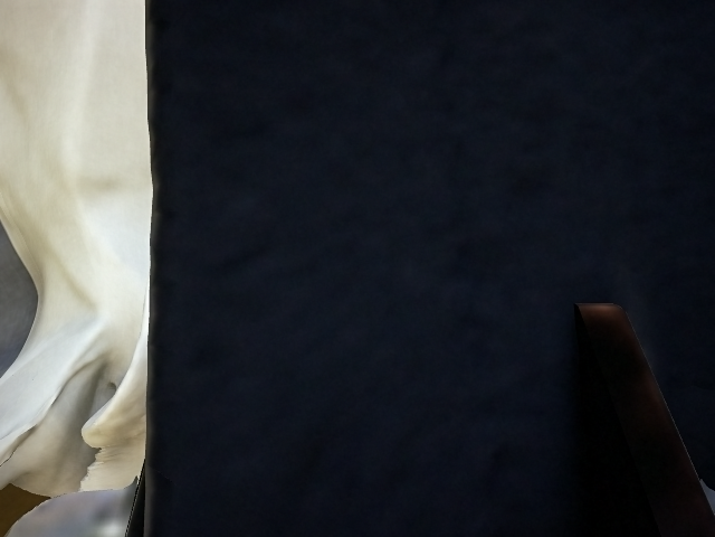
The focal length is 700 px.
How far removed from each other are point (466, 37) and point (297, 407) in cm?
5.7

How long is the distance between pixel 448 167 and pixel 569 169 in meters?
0.016

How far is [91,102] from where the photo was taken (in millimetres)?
190

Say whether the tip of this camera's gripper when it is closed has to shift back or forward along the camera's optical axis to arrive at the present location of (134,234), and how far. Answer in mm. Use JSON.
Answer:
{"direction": "forward", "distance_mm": 109}

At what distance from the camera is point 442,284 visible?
3.47 inches

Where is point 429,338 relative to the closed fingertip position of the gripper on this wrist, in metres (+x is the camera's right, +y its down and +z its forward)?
(0.002, -0.002, -0.014)

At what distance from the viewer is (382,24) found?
0.087m

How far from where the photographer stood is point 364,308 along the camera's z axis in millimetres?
77

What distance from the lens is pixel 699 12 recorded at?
0.325 feet

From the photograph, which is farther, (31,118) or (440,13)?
(31,118)

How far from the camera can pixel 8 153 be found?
21.2cm

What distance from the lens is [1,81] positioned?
0.207m

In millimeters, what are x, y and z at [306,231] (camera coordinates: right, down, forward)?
(-5, -4, 73)

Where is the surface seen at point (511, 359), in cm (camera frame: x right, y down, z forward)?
(1.9, 1.1, 8.8)

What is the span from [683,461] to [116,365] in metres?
0.174

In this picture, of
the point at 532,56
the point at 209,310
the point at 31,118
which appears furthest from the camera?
the point at 31,118

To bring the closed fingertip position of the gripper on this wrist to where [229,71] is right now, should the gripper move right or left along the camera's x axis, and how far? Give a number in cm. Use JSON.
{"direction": "left", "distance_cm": 1.9}

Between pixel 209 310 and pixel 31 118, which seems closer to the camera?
pixel 209 310

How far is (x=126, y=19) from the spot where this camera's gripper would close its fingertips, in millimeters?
137

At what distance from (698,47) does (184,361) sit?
0.274 ft

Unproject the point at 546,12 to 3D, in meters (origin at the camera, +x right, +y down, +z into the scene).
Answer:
(0.025, -0.034, 0.094)

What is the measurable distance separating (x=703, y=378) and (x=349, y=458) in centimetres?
6.3

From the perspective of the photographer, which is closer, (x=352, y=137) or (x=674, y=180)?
(x=352, y=137)

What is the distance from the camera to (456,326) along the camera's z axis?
0.089m

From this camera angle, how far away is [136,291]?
202 mm

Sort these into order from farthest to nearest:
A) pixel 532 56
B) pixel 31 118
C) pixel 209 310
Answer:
1. pixel 31 118
2. pixel 532 56
3. pixel 209 310

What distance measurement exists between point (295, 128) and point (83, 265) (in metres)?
0.149
